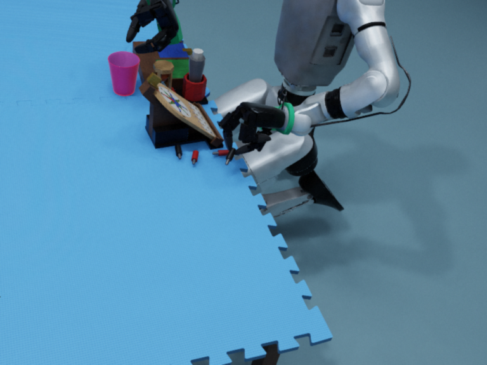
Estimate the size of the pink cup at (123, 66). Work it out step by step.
Physical size ≈ 10.6 cm
Edges: (123, 51), (123, 96)
Size in the image = 96 − 51 = 45 px
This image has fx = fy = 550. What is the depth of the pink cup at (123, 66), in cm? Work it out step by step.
Distance = focal length × physical size ÷ size in the image = 550 × 10.6 ÷ 45 = 129.6 cm
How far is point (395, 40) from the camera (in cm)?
266.9
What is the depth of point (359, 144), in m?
1.96
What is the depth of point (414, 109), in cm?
219.7
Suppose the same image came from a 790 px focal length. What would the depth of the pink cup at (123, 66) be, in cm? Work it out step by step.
Distance = focal length × physical size ÷ size in the image = 790 × 10.6 ÷ 45 = 186.1 cm
